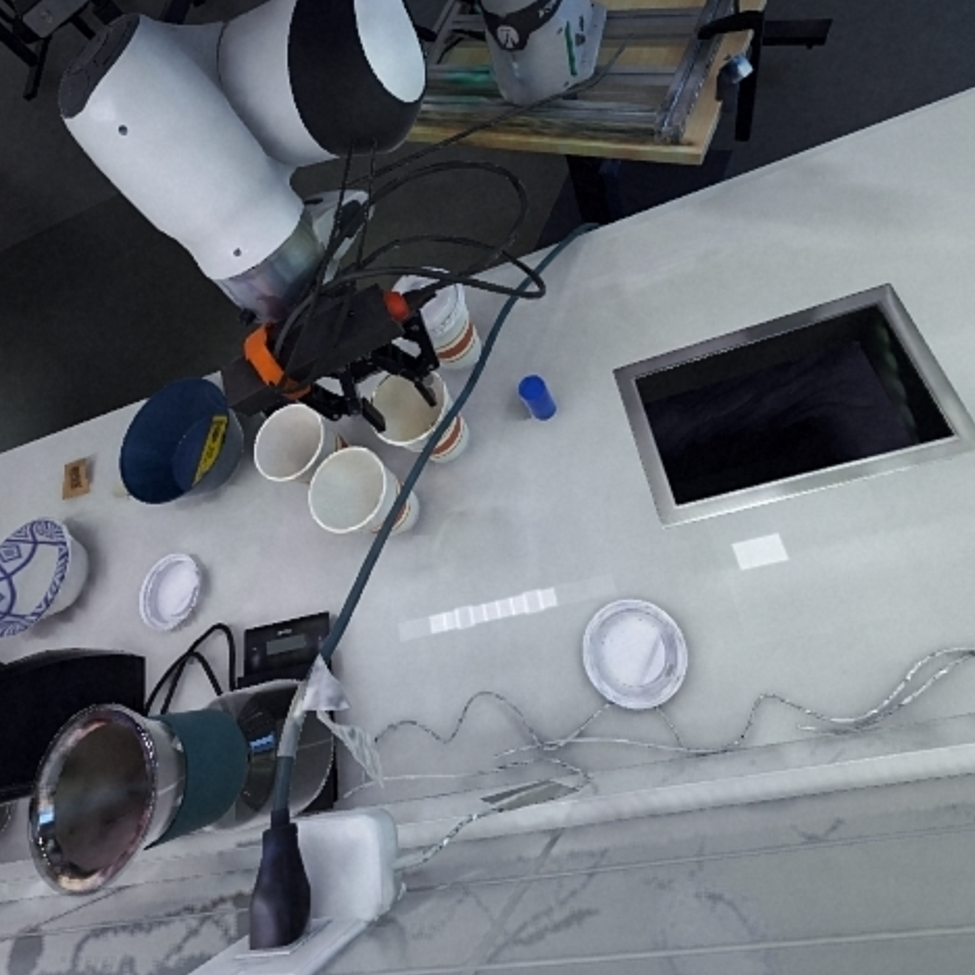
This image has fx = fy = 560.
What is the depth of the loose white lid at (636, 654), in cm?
50.6
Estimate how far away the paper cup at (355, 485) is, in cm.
56.0
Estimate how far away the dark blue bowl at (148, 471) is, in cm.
77.2
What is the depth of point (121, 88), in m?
0.30
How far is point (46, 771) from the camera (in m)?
0.41
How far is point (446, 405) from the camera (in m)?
0.56
